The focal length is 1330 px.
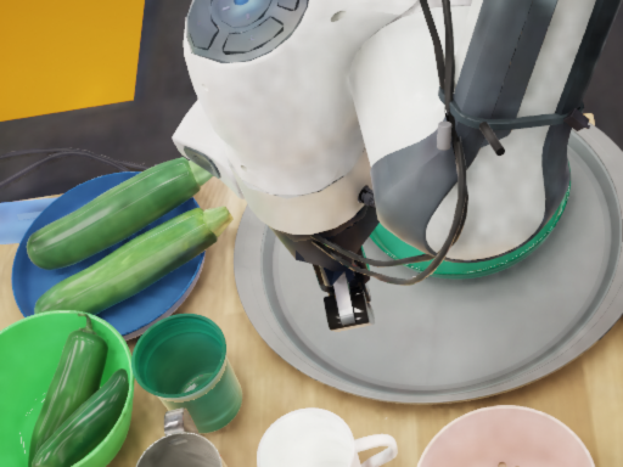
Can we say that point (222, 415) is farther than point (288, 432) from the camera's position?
Yes

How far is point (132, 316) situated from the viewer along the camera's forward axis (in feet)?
3.84

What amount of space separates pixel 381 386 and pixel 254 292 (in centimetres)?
14.7

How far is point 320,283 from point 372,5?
0.897ft

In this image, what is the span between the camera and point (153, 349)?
42.16 inches

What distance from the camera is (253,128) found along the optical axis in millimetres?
710

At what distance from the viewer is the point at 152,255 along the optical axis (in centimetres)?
115.1

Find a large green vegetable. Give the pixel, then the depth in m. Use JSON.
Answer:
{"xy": [117, 275], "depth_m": 1.152}

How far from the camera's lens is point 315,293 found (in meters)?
1.14

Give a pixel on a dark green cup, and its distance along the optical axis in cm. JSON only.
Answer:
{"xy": [202, 369], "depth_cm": 111.7}

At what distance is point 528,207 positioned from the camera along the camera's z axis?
667 millimetres

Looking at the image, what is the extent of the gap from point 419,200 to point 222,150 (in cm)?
18.8

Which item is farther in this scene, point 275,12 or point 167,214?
point 167,214

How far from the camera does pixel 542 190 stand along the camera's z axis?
2.182 feet

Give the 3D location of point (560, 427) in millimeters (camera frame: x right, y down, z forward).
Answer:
(173, 135, 926)

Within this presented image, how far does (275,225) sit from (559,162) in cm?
21.4

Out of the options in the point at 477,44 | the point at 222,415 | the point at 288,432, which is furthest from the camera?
the point at 222,415

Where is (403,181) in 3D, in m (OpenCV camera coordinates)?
(0.045, -0.026, 0.660)

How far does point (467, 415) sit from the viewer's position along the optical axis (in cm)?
94.3
